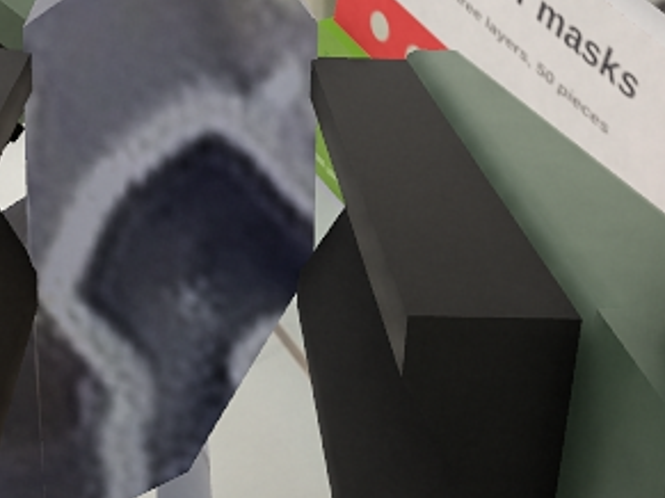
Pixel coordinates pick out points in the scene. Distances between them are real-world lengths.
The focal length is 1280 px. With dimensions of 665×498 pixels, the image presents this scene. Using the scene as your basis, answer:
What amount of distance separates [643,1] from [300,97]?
339 mm

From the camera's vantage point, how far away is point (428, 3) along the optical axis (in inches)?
19.38

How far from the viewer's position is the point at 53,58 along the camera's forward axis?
0.097m

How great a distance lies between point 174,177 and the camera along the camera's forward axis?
0.335 feet

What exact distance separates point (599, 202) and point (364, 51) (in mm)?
479

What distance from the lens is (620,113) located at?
426 mm

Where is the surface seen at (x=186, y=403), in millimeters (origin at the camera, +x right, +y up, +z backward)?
(-13, -13, -110)

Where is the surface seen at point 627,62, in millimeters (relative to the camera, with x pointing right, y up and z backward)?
(93, 59, -416)

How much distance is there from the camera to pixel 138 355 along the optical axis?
0.108m

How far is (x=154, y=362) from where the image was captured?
10.8 centimetres

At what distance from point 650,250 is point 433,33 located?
0.443 m

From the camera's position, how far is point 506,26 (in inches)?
18.07

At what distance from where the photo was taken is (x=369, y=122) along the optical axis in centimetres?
8.3

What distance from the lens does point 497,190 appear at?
71mm

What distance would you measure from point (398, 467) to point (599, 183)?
19 millimetres

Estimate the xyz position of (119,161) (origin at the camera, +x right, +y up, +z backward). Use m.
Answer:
(-0.017, 0.007, -0.101)
